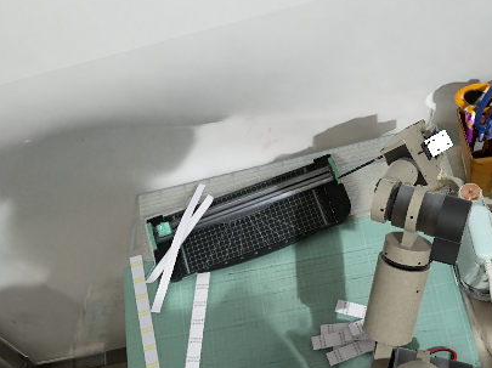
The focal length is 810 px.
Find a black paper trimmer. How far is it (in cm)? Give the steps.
Location: (228, 222)
Endpoints: (178, 250), (343, 186)
Size in the image = sqrt((343 - 178)**2 + (250 - 186)**2) = 177 px
Actual size ~ 33.3 cm
Depth = focal length * actual size / size in the image = 810 * 33.3 / 177 = 152.4 cm
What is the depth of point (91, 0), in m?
1.19
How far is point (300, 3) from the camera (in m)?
1.24
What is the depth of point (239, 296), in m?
1.48
